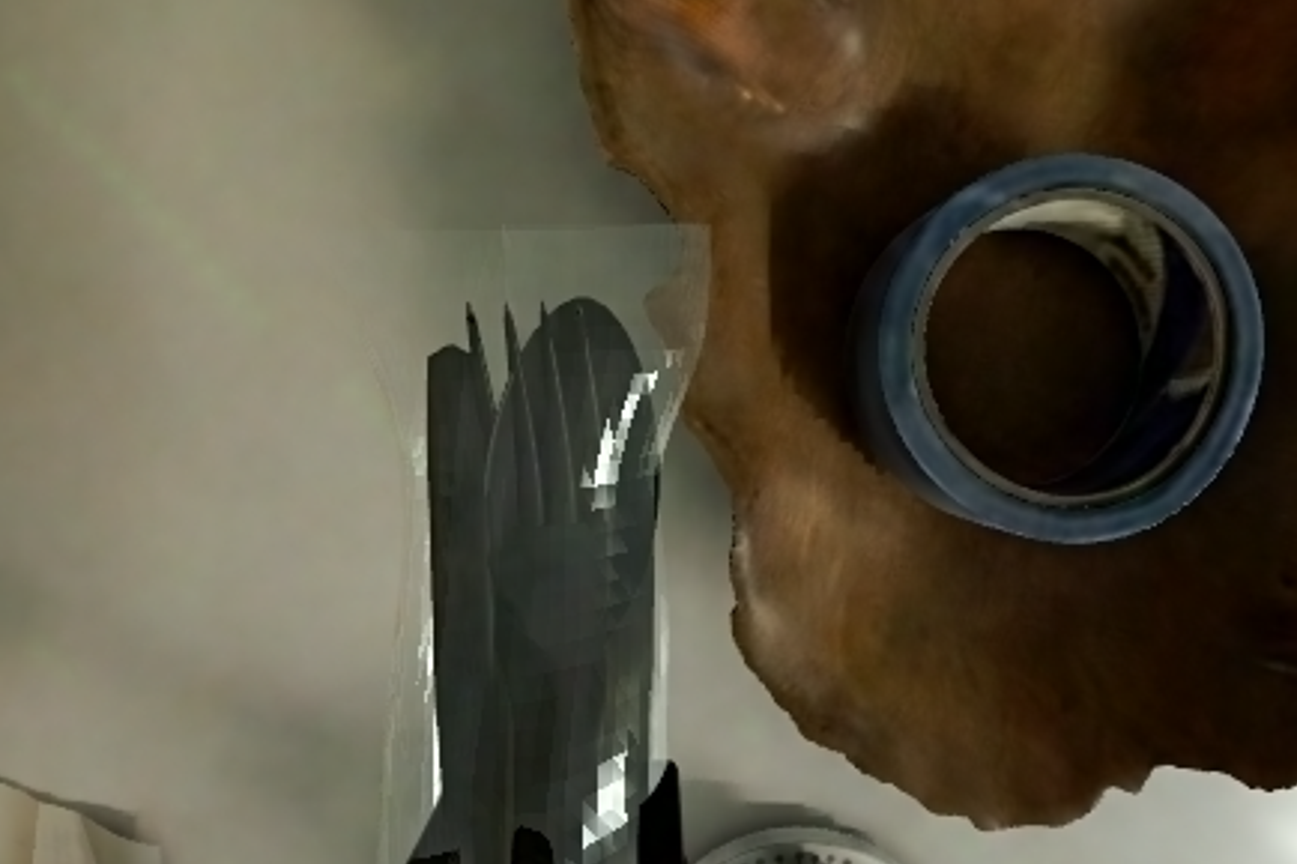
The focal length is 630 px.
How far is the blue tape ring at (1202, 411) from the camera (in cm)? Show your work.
Real span ≈ 10.0 cm
Edge pixels: (863, 279), (1251, 408)
Span in pixels = √((1251 − 863)² + (408 − 279)²) = 409 px
Distance = focal length × real span ÷ span in pixels = 630 × 10.0 ÷ 409 = 15.4 cm
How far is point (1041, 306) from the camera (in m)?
0.186
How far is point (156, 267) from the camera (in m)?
0.197
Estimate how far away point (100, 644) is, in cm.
21.3
